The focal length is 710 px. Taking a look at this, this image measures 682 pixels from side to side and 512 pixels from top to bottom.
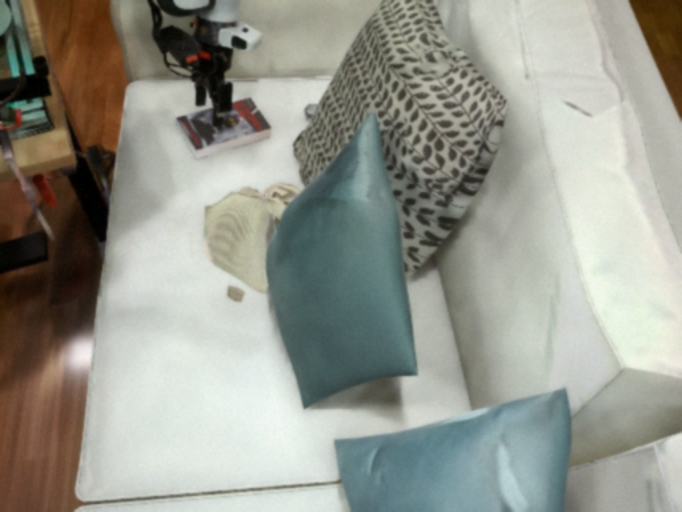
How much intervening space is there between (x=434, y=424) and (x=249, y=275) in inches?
19.45

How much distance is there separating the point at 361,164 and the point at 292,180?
418 millimetres

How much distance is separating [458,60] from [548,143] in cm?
19.3

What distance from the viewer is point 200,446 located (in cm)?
117.2

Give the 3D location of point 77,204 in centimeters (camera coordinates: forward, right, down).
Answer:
(201.0, -74.4, -14.5)

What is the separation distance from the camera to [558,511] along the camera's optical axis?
0.825 meters

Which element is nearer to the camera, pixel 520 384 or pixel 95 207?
pixel 520 384

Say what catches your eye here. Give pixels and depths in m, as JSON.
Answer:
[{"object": "book", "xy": [231, 135], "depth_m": 1.487}, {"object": "blue pillow", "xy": [341, 238], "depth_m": 1.058}]

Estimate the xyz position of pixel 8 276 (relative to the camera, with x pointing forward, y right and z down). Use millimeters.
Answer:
(1884, -882, 55)

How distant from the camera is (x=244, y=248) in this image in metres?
1.336

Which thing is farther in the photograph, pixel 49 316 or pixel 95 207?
pixel 49 316

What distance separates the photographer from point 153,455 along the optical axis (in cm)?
116.3

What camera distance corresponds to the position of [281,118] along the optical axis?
157.1 centimetres

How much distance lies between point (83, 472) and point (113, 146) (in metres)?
1.208

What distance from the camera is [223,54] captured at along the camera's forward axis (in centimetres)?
136.4

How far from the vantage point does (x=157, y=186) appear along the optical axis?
4.694 feet

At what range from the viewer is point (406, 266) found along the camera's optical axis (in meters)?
1.297

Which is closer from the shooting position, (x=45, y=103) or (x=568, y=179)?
(x=568, y=179)
